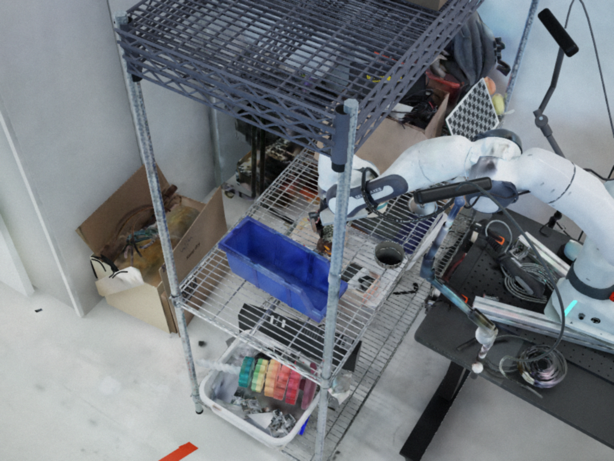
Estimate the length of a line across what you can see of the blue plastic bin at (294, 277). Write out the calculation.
Physical span ≈ 17.2 cm
Opposite edges: (265, 291), (294, 240)
Span in pixels = √((294 - 265)² + (291 - 240)²) = 59 px
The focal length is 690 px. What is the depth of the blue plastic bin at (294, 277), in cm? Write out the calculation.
Distance = focal length × physical span / span in pixels = 690 × 17.2 / 59 = 201.2 cm
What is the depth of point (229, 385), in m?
2.468
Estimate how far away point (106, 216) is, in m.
2.599
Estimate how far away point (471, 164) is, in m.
1.649
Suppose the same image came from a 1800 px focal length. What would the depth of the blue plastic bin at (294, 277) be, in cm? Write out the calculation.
Distance = focal length × physical span / span in pixels = 1800 × 17.2 / 59 = 524.7 cm
